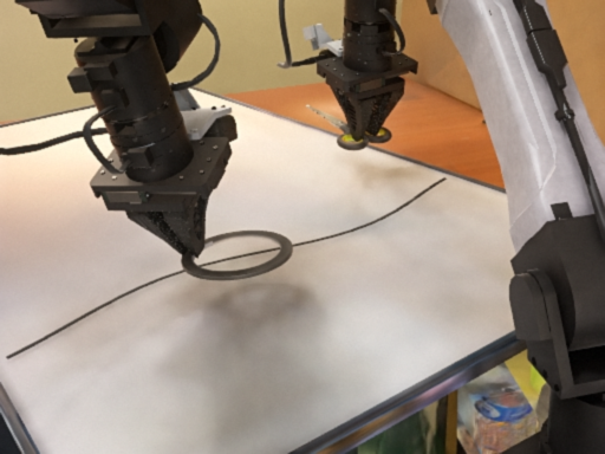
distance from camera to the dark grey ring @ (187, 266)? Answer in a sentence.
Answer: From the lens, the dark grey ring @ (187, 266) is about 60.8 cm away.
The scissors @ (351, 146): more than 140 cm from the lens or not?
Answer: No
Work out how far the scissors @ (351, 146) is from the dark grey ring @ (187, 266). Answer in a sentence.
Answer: The direct distance between the scissors @ (351, 146) and the dark grey ring @ (187, 266) works out to 32.1 cm.
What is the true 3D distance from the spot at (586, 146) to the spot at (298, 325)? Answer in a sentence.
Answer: The segment joining the spot at (586, 146) and the spot at (298, 325) has a length of 27.6 cm.
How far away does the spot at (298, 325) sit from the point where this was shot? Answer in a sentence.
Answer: Looking through the camera, the spot at (298, 325) is about 59.6 cm away.
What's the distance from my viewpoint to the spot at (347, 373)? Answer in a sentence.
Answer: Looking through the camera, the spot at (347, 373) is about 53.2 cm away.
